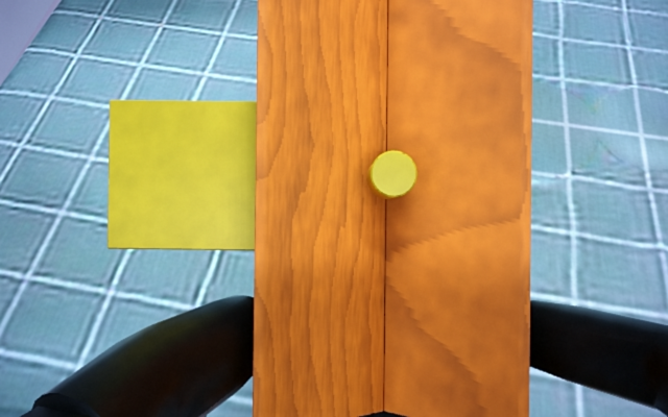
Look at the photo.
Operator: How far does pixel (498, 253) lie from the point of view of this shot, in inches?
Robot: Its depth is about 3.6 in.
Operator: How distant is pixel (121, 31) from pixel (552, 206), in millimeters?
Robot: I'd say 314 mm.
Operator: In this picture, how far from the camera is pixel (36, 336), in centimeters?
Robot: Close to 23.1 cm.
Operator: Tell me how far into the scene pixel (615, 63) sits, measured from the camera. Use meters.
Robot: Roughly 0.312 m from the viewpoint.
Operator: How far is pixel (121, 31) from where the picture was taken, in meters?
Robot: Maybe 0.331 m.
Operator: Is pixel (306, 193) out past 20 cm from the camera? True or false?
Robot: false
